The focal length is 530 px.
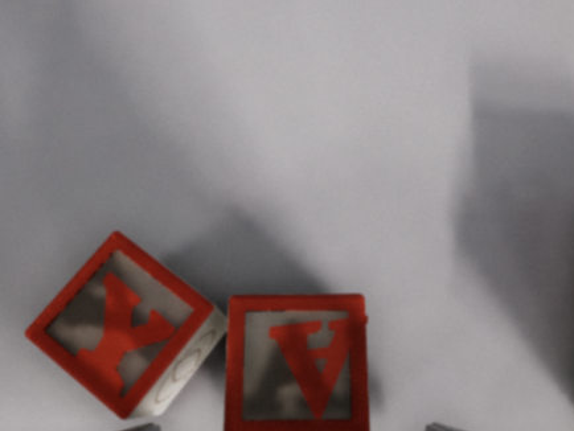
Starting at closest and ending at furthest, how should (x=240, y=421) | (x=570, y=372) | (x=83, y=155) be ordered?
(x=240, y=421) → (x=570, y=372) → (x=83, y=155)

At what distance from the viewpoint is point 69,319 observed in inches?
4.51

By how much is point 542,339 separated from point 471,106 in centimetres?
7.2

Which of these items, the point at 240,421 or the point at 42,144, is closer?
the point at 240,421

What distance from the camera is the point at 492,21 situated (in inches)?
6.85

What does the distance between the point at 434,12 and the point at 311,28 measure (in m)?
0.041

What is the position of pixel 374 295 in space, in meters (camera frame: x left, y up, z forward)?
(-0.024, -0.022, 0.145)

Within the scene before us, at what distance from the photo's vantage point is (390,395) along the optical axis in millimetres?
136

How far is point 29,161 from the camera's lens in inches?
6.30

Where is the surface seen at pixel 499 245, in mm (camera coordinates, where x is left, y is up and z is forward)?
(-61, -9, 149)

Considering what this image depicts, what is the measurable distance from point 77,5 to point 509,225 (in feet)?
0.508

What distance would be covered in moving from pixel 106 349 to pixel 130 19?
0.114 meters

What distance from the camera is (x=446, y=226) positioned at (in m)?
0.151

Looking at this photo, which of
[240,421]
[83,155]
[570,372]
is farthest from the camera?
[83,155]

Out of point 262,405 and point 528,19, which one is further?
point 528,19

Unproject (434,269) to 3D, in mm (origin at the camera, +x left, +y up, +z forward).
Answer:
(-42, -15, 147)

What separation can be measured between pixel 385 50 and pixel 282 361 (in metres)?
0.108

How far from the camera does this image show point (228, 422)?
10.6 cm

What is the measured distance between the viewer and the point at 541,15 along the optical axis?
174 mm

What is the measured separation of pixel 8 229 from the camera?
0.153 metres

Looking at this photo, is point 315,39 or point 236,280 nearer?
point 236,280

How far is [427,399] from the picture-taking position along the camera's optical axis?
136 millimetres

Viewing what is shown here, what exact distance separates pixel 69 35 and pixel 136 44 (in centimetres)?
2.3
